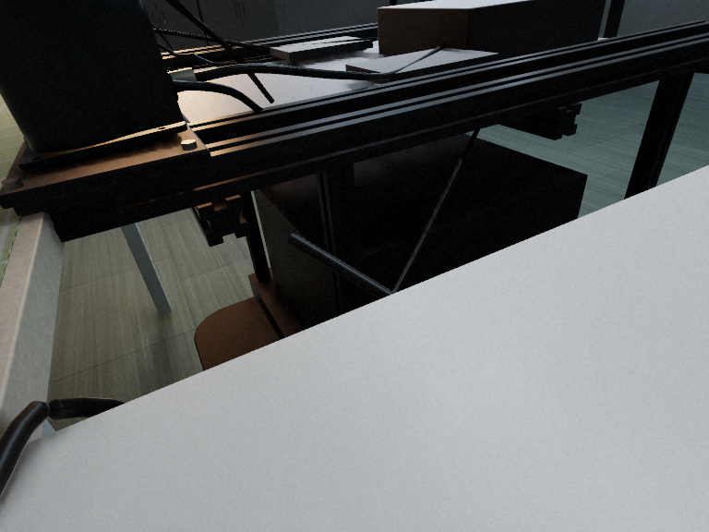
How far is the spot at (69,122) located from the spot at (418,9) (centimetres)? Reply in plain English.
53.0 cm

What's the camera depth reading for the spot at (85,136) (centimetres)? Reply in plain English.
It's roughly 24.8 cm from the lens.

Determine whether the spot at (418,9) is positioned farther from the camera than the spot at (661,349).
Yep.

